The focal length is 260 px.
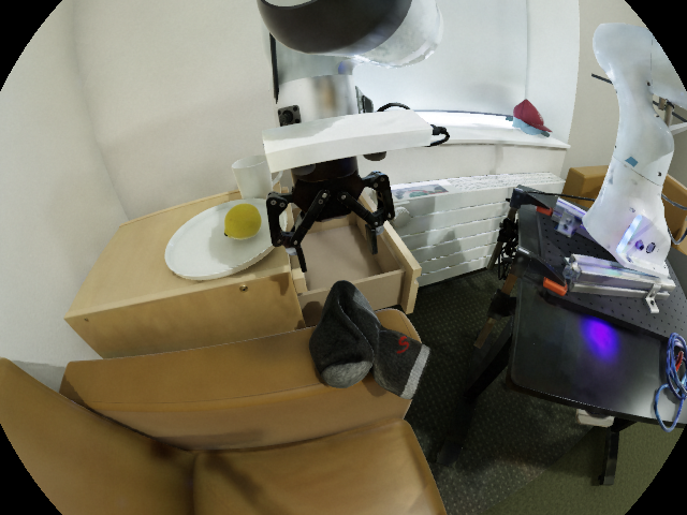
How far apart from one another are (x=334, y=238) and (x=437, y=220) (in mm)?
398

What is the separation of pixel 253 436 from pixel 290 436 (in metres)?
0.071

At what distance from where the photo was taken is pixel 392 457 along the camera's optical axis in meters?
0.389

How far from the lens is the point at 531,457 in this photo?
23.26 inches

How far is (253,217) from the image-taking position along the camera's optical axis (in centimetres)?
44.9

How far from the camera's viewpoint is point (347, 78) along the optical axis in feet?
0.678

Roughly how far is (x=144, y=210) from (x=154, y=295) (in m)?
0.544

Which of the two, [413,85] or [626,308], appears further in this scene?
[413,85]

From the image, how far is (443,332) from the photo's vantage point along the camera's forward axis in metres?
1.096

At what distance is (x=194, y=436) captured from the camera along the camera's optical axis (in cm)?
35.1

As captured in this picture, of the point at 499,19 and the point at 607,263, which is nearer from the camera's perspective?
the point at 607,263

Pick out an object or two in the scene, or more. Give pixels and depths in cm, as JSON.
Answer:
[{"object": "lemon", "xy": [236, 224], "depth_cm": 43.6}]

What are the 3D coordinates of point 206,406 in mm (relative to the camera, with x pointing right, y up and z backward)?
(-181, -197, -276)

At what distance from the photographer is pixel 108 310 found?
13.81 inches

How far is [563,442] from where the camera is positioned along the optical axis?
588mm

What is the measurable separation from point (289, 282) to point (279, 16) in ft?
1.214

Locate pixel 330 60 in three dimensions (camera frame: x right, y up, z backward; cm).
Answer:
(-1.2, 17.6, -18.9)

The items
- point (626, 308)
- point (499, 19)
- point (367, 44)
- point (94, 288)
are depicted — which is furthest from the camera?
point (499, 19)
